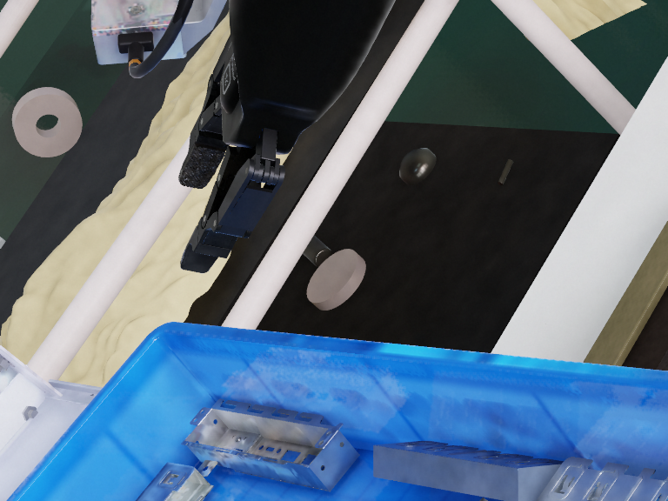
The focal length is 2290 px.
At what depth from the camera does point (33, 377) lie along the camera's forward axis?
1.49 metres

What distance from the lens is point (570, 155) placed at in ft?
7.56

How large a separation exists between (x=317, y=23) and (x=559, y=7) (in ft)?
3.84

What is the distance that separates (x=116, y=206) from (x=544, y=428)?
115.8 centimetres

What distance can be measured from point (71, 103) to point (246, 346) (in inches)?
53.74

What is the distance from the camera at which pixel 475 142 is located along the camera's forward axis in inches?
96.43

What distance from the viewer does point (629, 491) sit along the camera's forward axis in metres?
1.00

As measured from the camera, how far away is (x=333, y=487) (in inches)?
46.88

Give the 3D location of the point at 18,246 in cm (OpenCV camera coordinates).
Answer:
(-34.4, -0.4, 249.3)

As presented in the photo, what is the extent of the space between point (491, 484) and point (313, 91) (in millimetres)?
240

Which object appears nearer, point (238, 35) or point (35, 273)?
point (238, 35)

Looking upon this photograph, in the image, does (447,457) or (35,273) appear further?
(35,273)

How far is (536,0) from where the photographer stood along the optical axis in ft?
7.44

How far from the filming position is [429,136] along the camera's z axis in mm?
2526

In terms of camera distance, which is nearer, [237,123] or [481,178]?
[237,123]

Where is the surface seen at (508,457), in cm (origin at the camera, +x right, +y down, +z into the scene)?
(8.2, 9.7, 107.2)

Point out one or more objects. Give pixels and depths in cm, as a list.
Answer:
- silver metal bracket [418, 463]: 109.7 cm

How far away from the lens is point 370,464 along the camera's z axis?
1.19 metres
